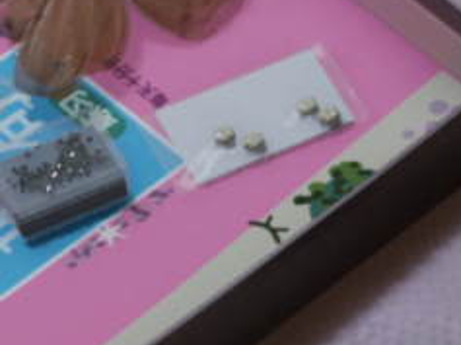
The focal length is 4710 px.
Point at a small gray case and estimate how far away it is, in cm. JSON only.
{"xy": [65, 154], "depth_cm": 171.2}
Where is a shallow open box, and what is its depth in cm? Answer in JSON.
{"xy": [351, 221], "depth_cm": 167.9}
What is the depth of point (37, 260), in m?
1.705
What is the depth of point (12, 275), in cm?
170.1
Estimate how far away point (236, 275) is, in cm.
169.6
